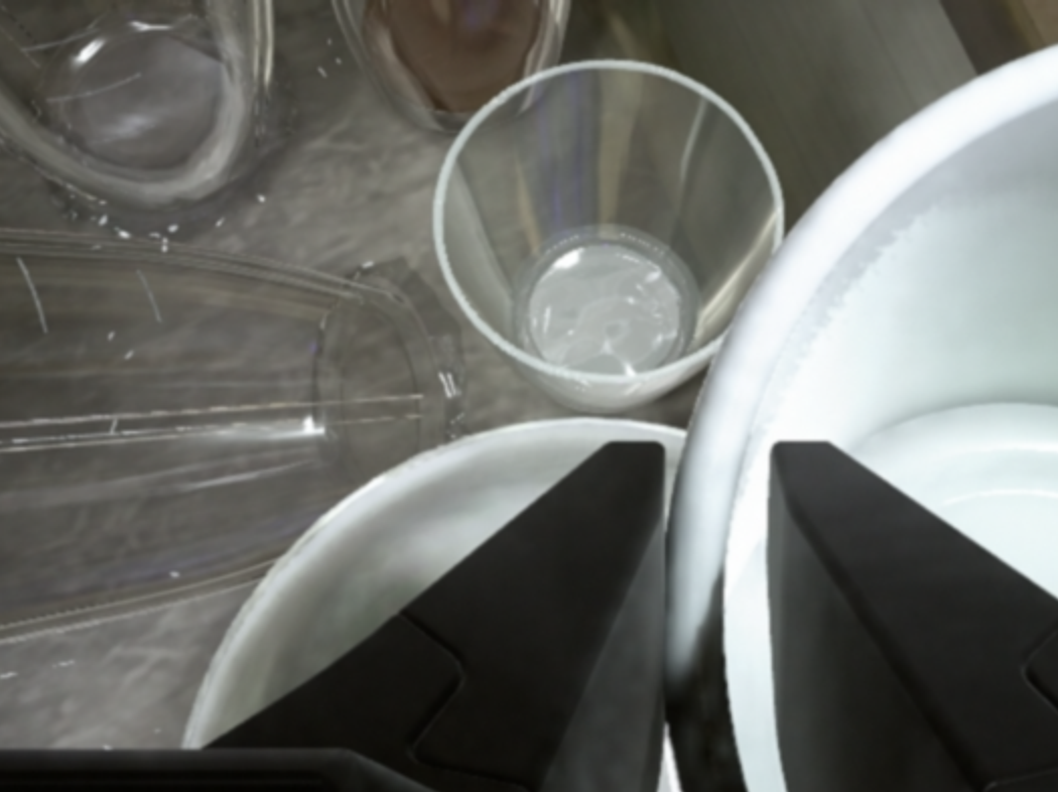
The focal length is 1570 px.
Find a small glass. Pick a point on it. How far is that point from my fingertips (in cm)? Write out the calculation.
Where the fingertips would meet: at (703, 513), depth ≈ 11.2 cm
Small glass: at (649, 254), depth ≈ 40.4 cm
Forward = object depth − fingertip depth = 40.4 − 11.2 = 29.2 cm
Right of the fingertips ≈ -0.7 cm
Down from the fingertips ≈ -5.2 cm
Total distance = √(forward² + right² + down²) = √(29.2² + (-0.7)² + (-5.2)²) = 29.7 cm
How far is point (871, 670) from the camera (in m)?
0.08
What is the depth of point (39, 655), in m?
0.38
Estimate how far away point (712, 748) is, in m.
0.10
